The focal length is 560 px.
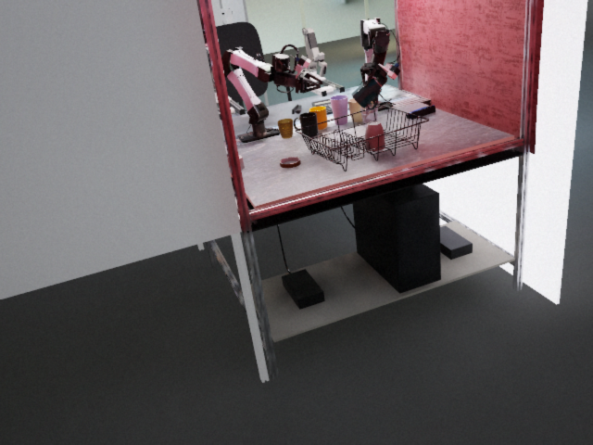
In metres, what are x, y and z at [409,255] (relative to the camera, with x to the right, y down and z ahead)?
(0.473, 0.138, 2.355)

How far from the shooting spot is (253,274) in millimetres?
2070

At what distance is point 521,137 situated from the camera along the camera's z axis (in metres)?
2.30

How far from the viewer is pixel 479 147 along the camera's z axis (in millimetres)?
2244

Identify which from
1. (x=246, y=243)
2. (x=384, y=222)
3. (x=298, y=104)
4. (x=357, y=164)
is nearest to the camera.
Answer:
(x=246, y=243)

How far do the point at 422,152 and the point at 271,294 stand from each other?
0.92m

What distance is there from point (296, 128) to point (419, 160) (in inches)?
28.35

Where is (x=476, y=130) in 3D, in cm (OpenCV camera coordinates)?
(77.2, -39.5, 239.8)

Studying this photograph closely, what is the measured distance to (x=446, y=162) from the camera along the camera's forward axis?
7.213ft

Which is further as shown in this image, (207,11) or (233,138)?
(233,138)

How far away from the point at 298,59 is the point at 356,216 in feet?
2.52

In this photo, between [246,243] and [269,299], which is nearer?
[246,243]

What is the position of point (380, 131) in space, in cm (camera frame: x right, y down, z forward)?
(33.2, -36.2, 222.0)

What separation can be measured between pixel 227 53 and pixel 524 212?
1.50 meters

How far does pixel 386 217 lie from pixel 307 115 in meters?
0.66

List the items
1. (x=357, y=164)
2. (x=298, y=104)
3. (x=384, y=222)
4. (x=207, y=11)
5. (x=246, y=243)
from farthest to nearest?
1. (x=298, y=104)
2. (x=384, y=222)
3. (x=357, y=164)
4. (x=246, y=243)
5. (x=207, y=11)

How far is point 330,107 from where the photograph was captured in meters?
2.94

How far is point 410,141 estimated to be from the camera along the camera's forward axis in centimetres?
231.3

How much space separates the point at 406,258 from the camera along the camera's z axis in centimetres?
235.5

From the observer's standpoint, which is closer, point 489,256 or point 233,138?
point 233,138

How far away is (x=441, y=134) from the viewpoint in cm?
240.3

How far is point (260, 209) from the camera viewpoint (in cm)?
200.1

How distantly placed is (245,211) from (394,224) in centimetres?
66.0
